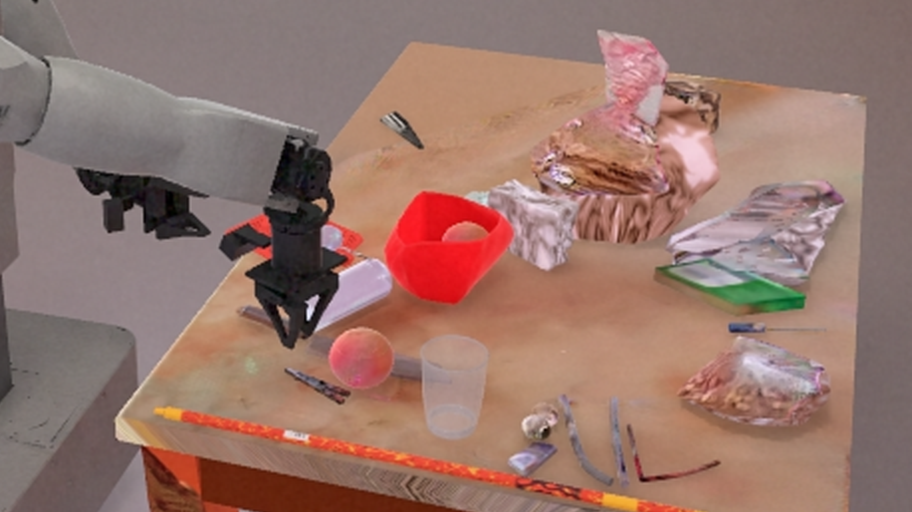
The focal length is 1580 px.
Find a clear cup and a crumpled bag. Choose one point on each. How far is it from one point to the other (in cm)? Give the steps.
Clear cup: pixel (441, 389), depth: about 171.7 cm
Crumpled bag: pixel (550, 234), depth: about 207.0 cm
Gap across the image: about 22.5 cm
Depth gap = 207.0 - 171.7 = 35.3 cm
Straight-line distance = sqrt(gap across the image^2 + depth gap^2) = sqrt(22.5^2 + 35.3^2) = 41.9 cm
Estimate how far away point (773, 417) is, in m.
1.750
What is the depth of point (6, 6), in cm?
229.2
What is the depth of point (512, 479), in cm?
166.8
